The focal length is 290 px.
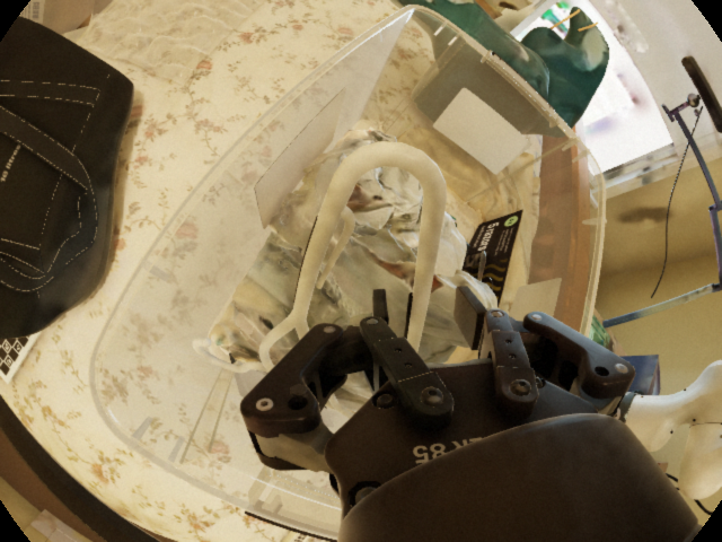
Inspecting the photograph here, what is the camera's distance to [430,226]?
113mm

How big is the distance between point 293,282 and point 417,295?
189 mm

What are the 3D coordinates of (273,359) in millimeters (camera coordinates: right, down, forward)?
(-99, 101, 315)

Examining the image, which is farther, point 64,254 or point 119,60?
point 119,60

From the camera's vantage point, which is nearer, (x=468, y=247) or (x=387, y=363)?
(x=387, y=363)

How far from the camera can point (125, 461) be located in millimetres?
272

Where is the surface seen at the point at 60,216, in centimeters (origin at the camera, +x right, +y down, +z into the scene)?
(-37.1, -6.8, 22.3)

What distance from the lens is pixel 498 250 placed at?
1.498ft

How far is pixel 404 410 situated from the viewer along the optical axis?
7.7 cm

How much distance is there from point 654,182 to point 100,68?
82.03 inches

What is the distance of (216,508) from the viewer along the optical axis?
0.31 metres

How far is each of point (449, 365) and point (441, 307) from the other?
122 millimetres

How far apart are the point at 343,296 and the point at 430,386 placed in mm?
192

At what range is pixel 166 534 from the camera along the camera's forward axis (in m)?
0.28

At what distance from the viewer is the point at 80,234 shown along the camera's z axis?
0.824 ft

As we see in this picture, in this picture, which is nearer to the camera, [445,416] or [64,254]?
[445,416]

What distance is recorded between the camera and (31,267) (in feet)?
0.65
